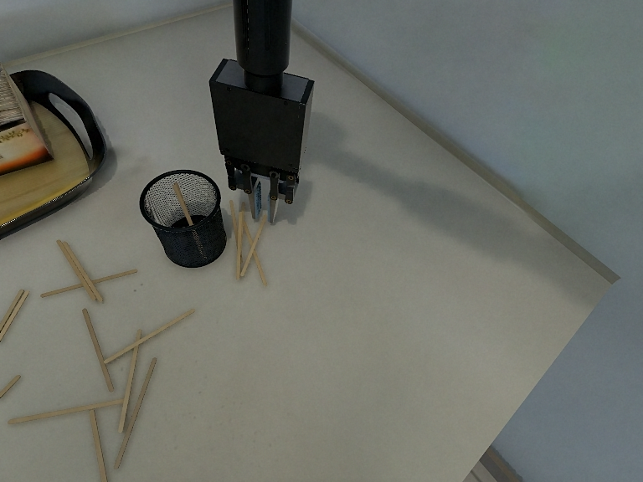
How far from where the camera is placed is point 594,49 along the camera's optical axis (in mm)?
429

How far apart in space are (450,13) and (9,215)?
0.699 meters

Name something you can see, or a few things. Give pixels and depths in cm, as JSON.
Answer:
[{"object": "black mesh cup", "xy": [190, 257], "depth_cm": 44.8}, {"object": "cardboard tea box", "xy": [17, 146], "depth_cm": 48.0}, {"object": "beige wooden stirrer", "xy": [90, 284], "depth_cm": 43.8}, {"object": "tray", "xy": [40, 195], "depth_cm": 49.4}]

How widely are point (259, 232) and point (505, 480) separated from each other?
1168mm

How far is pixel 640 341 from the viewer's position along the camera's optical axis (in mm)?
574

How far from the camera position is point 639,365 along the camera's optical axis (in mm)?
596

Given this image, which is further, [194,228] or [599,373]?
[599,373]

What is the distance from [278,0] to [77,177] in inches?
16.87

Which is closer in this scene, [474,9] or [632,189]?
[632,189]

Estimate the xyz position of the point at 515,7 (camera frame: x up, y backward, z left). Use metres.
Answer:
(0.314, -0.470, -0.261)

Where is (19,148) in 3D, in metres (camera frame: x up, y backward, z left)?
(0.128, -0.484, 0.418)

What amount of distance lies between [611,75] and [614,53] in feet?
0.081

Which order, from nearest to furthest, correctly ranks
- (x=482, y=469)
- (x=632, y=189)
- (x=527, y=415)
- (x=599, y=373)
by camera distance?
1. (x=632, y=189)
2. (x=599, y=373)
3. (x=527, y=415)
4. (x=482, y=469)

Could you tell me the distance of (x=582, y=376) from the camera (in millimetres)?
701

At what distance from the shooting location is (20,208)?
0.480 metres

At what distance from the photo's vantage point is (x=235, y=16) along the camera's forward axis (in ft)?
0.892

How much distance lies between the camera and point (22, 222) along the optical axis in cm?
46.0

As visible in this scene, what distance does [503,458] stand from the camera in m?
1.105
